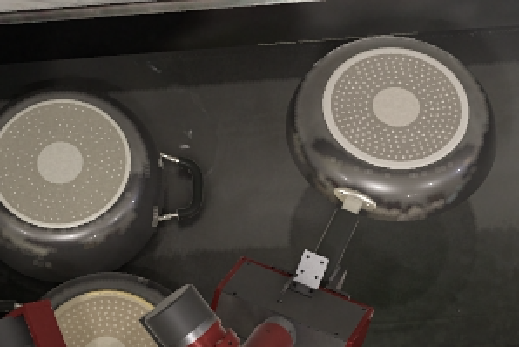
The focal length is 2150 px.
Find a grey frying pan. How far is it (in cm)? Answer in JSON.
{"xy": [420, 157], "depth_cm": 233.1}
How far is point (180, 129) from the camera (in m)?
2.57
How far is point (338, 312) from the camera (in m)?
2.19
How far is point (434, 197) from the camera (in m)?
2.33
